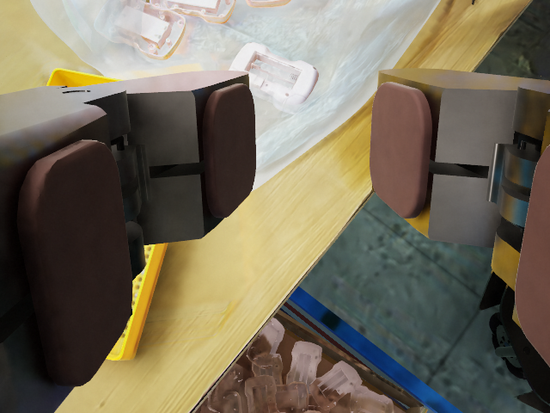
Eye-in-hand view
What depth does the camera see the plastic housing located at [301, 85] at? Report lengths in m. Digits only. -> 0.492
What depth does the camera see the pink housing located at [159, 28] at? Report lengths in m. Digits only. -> 0.515
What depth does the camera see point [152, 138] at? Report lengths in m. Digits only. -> 0.103
